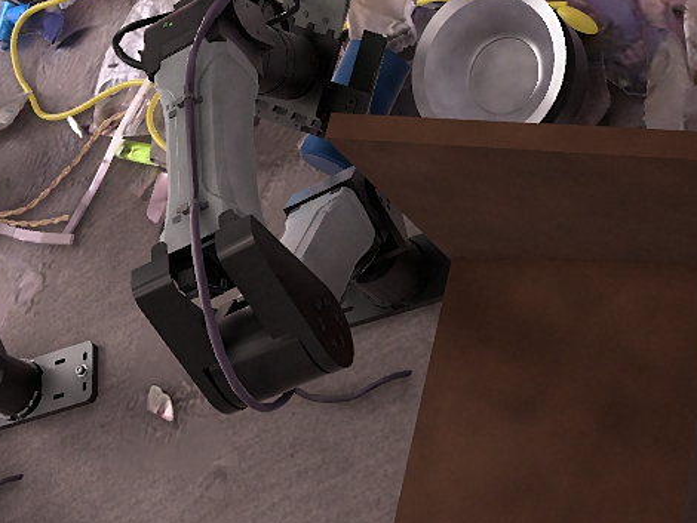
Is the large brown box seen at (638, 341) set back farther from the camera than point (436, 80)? No
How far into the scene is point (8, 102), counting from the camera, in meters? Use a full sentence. Point (8, 102) lies at roughly 1.401 metres from the camera.
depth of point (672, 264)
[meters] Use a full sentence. From the lens, point (672, 264) is about 0.801 metres away.
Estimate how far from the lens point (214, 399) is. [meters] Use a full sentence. In this image, the depth of point (214, 399) is roughly 0.729 metres.
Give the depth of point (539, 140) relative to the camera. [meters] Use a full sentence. Along the camera's viewing axis, point (539, 140) is 0.682 metres out.
